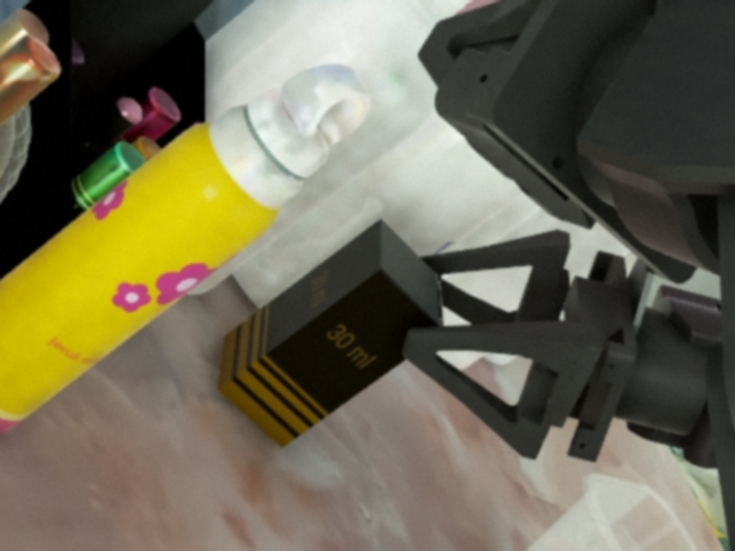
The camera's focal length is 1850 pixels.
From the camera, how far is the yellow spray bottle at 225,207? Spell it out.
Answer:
six hundred fifty-three millimetres
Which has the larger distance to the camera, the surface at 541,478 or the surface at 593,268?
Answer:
the surface at 541,478
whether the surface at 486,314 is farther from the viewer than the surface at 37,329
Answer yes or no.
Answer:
yes
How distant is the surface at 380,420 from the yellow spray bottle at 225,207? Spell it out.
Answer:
three hundred eighty-seven millimetres
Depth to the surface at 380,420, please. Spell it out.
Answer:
one thousand twenty-one millimetres
